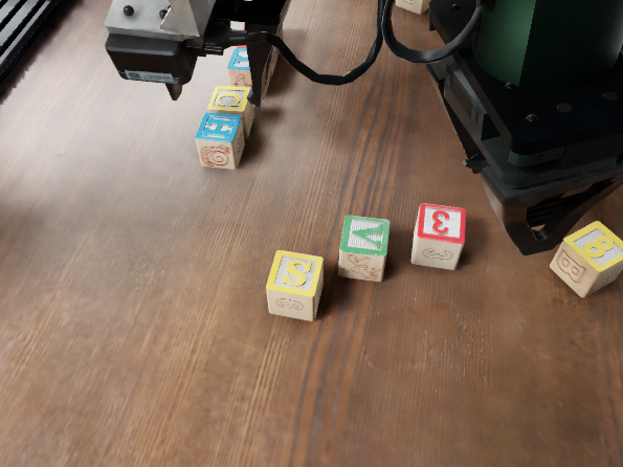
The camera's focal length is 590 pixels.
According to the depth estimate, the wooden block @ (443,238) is 37.7 cm from the camera.
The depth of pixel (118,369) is 35.4 cm.
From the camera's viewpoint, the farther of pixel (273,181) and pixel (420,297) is pixel (273,181).
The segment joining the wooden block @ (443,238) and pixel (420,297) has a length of 4.2 cm.
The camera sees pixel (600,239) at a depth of 37.6 cm.
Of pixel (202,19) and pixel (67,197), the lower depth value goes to pixel (202,19).
